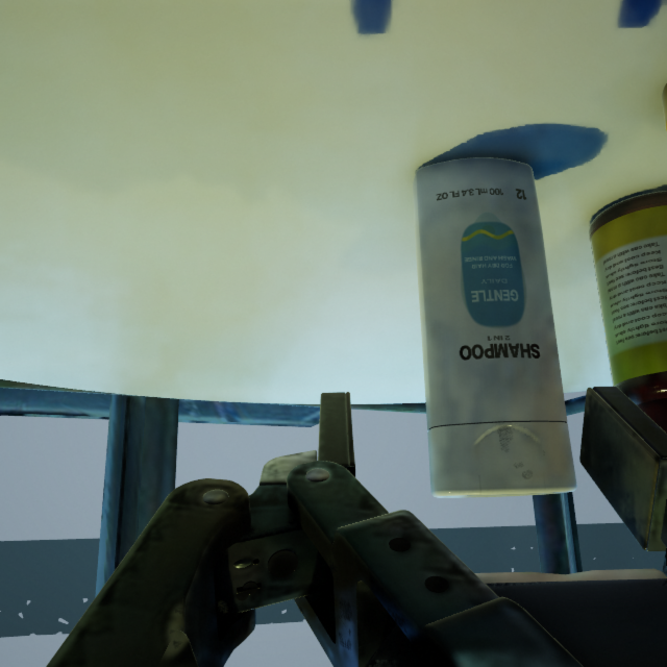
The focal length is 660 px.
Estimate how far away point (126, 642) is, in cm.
8.1
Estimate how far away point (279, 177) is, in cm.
25.1
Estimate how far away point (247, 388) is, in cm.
60.5
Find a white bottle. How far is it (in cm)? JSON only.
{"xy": [471, 257], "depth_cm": 22.8}
